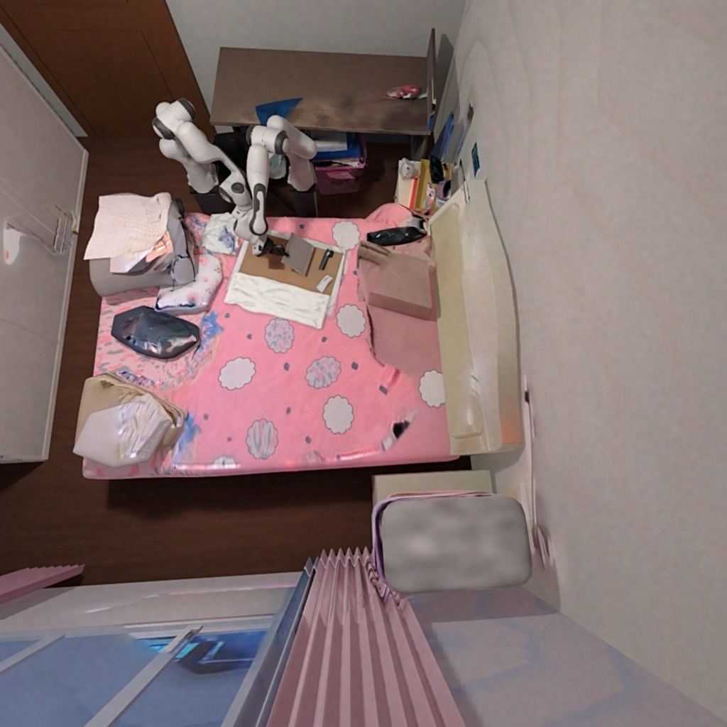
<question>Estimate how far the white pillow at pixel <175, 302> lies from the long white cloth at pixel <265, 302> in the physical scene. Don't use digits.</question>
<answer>Fifty centimetres</answer>
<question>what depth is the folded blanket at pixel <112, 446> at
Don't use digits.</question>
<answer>Two hundred six centimetres</answer>
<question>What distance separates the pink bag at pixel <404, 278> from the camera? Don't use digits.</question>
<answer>Two hundred thirty-three centimetres</answer>
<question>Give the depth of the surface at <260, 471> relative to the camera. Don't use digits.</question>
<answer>Two hundred twenty-four centimetres</answer>
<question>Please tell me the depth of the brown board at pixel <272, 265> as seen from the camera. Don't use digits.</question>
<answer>Two hundred fifty-five centimetres</answer>
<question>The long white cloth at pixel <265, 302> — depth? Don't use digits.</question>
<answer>Two hundred forty-seven centimetres</answer>
